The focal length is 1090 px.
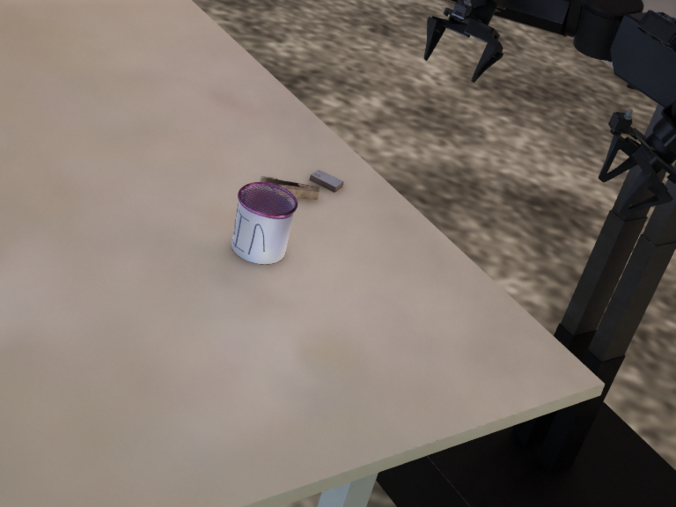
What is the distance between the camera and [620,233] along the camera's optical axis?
91.77 inches

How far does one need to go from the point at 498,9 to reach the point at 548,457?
1.11 meters

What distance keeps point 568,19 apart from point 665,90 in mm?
266

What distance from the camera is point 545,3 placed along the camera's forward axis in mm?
2179

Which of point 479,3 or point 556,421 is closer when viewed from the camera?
point 479,3

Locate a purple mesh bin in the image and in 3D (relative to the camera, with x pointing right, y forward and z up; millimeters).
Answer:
(257, 212), at (-118, 1586, 60)

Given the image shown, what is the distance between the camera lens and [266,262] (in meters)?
1.64

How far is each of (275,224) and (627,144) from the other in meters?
0.60

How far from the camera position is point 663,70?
2022 mm

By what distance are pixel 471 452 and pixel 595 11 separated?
1.08 meters

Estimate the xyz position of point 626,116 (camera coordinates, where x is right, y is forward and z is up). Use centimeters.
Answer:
(44.2, 166.7, 21.0)

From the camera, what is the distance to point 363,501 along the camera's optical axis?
158.7cm

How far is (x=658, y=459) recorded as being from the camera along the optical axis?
9.015 ft

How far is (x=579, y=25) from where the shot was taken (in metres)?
2.17

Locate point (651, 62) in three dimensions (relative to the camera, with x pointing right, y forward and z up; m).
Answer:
(0.590, 2.040, 0.360)

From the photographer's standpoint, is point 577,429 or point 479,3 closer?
point 479,3

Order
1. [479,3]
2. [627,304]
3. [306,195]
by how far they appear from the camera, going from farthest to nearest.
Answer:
[627,304] > [479,3] > [306,195]

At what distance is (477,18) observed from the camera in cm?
197.7
